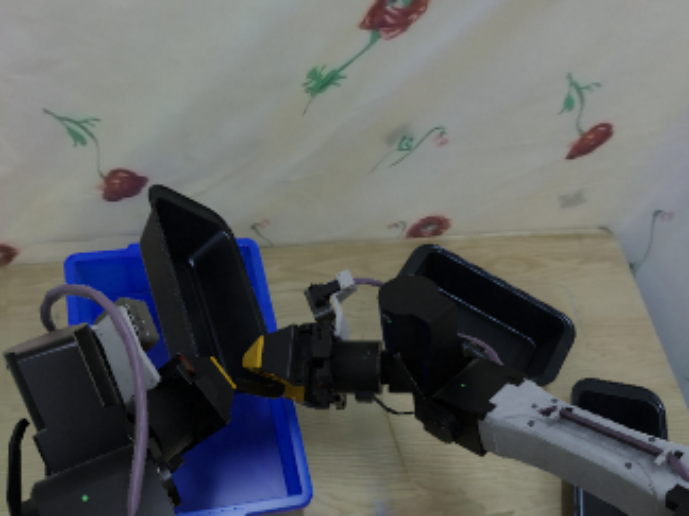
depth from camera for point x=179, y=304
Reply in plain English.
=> Estimated at 0.622m.
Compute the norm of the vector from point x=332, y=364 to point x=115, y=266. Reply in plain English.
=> Around 0.362m.
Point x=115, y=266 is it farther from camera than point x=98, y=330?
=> Yes
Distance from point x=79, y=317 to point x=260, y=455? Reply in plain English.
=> Around 0.283m.
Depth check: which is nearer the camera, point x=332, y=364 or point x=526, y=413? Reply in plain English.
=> Pretty sure it's point x=526, y=413.
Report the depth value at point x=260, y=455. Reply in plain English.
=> 0.809m.
